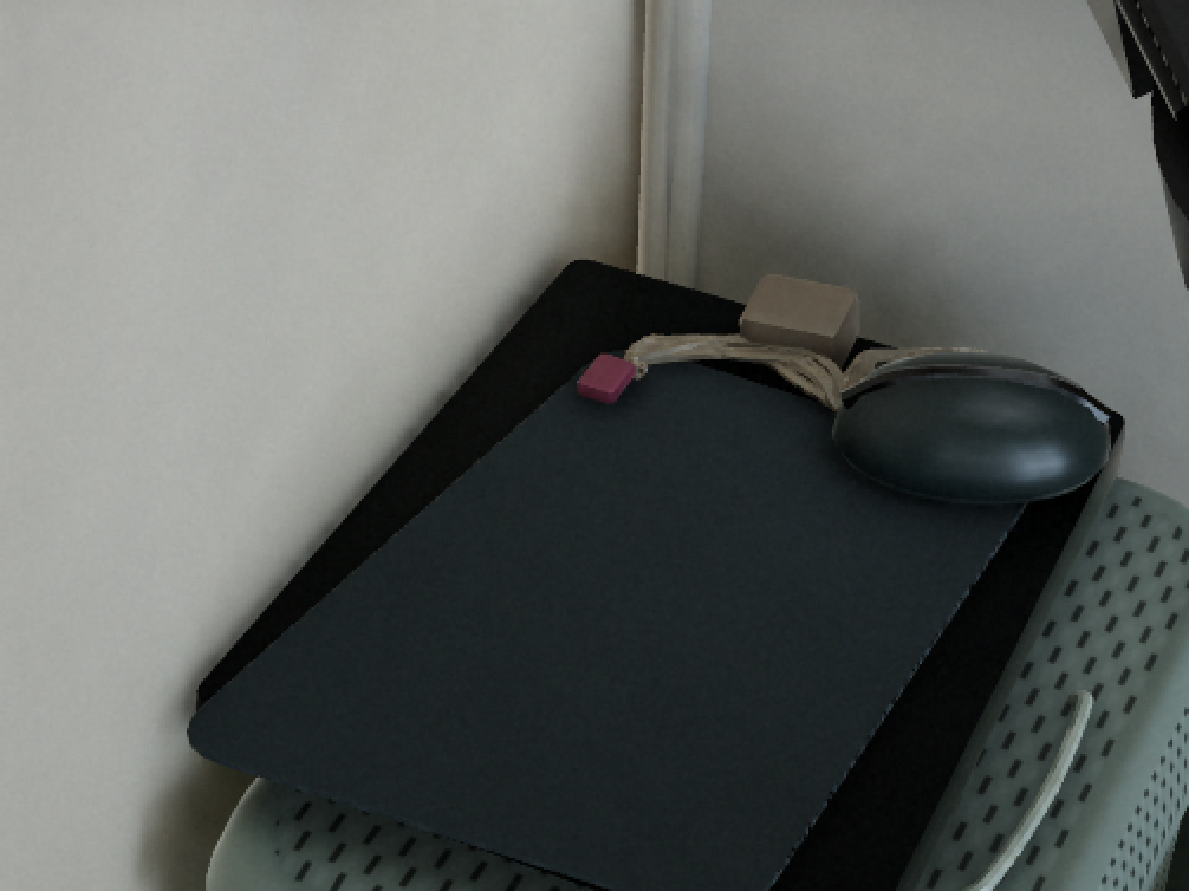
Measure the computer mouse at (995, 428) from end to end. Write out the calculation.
True size ≈ 9.6 cm
Edge pixels: (837, 418), (1108, 436)
Size in the image = √((1108 - 837)² + (436 - 418)²) = 272 px
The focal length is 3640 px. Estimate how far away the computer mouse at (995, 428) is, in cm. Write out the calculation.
Distance from the camera = focal length · true size / size in the image = 3640 · 9.6 / 272 = 128.5 cm
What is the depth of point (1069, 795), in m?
1.211
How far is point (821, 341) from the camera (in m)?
1.326
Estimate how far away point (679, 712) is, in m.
1.193
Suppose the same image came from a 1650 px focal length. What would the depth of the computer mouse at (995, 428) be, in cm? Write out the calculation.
Distance from the camera = focal length · true size / size in the image = 1650 · 9.6 / 272 = 58.2 cm
